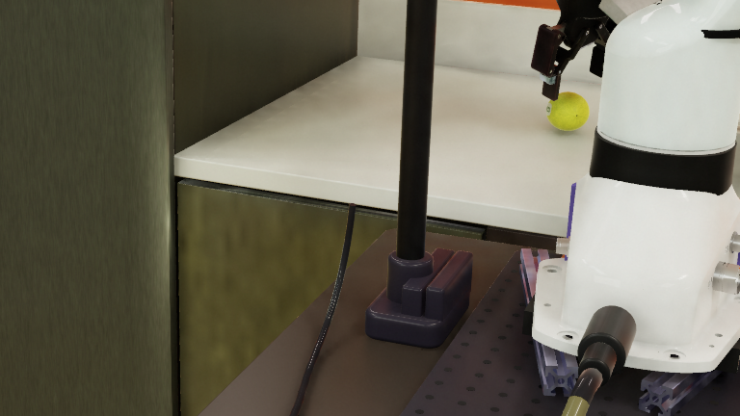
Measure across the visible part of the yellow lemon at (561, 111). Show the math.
Real size: about 5.5 cm
Edge pixels: (546, 111), (589, 111)
Apparent size = 589 - 546 = 43 px
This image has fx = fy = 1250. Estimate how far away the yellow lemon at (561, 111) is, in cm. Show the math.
Depth = focal length * real size / apparent size = 1250 * 5.5 / 43 = 159.9 cm
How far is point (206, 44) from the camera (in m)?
1.510
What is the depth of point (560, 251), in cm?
105.0
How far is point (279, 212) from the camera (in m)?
1.440
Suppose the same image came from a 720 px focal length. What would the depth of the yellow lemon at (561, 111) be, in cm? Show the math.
Depth = focal length * real size / apparent size = 720 * 5.5 / 43 = 92.1 cm
